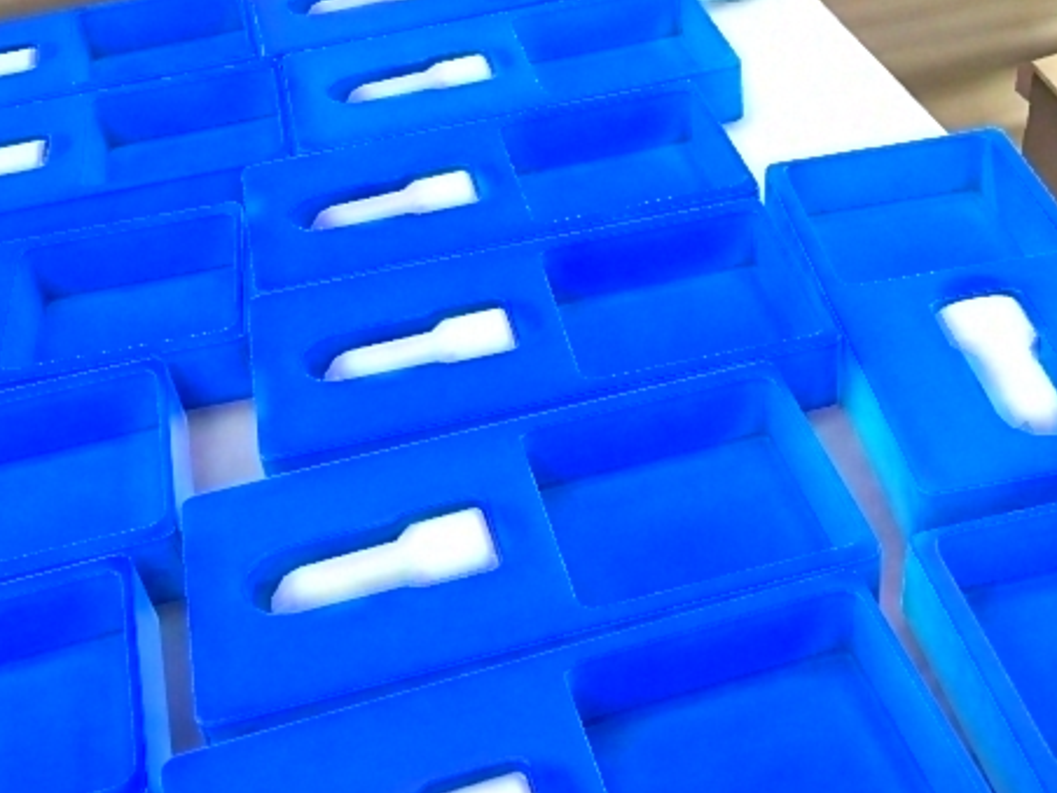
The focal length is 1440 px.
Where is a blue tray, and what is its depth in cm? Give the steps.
Pixel: (616, 33)
Edges: (285, 83), (731, 49)
Apparent size = sqrt((731 - 285)**2 + (83 - 49)**2) = 447 px
Physical size ~ 16.7 cm
Depth = focal length * physical size / apparent size = 1440 * 16.7 / 447 = 53.8 cm
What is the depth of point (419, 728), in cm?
31.1
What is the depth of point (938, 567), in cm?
33.1
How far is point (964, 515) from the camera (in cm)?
35.5
